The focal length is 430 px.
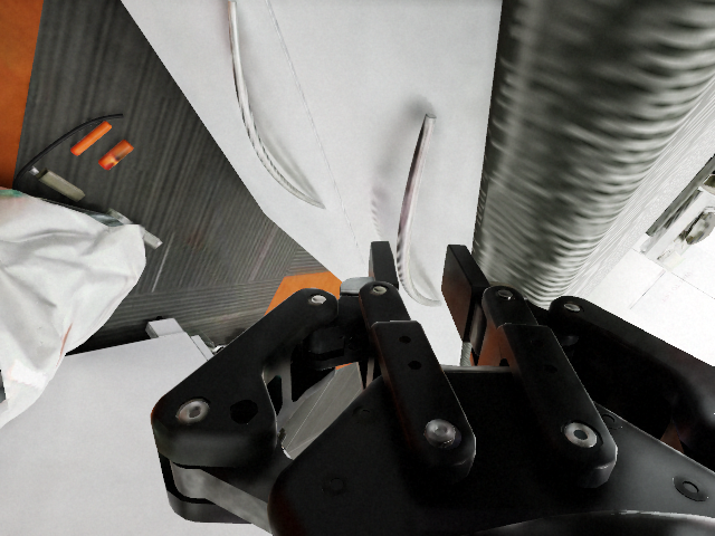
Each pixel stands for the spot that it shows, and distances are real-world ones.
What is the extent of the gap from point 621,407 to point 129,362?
0.81 meters

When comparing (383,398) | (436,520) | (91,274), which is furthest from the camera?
(91,274)

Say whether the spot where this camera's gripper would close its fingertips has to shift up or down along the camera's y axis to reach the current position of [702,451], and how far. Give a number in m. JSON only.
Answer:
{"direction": "down", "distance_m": 0.039}

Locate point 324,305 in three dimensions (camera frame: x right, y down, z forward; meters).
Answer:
(-0.009, 0.010, 0.118)

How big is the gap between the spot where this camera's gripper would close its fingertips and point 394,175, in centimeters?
9.9

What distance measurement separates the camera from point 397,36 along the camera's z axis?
0.16 meters

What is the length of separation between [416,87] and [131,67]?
52.8cm

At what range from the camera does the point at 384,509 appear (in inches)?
2.69

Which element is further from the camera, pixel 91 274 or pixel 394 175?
pixel 91 274

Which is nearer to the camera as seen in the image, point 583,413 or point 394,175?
point 583,413

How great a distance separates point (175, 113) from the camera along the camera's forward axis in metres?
0.64

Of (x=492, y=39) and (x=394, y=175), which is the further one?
(x=394, y=175)

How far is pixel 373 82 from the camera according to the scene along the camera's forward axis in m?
0.20

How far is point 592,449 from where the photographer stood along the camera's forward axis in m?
0.07

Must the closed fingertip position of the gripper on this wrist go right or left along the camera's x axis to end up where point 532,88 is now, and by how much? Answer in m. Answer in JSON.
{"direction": "right", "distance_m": 0.030}

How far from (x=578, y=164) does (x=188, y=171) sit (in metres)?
0.69

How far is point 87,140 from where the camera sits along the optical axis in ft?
1.85

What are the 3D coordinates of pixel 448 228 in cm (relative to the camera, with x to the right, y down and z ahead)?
(5.4, -2.4, 25.5)

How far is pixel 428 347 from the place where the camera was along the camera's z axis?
3.79 inches

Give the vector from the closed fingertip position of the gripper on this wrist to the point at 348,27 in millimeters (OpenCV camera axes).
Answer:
(-28, -102, 10)

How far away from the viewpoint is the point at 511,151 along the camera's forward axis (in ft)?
0.52

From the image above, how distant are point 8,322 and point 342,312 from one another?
0.43m

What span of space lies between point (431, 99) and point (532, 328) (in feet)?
0.37

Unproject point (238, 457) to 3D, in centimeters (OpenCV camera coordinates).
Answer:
(-2.2, 3.5, 7.9)

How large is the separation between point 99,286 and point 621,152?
623mm

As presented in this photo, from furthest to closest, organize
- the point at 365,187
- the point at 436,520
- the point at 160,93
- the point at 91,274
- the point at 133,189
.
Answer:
the point at 133,189
the point at 160,93
the point at 91,274
the point at 365,187
the point at 436,520

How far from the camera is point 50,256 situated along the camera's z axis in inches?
19.39
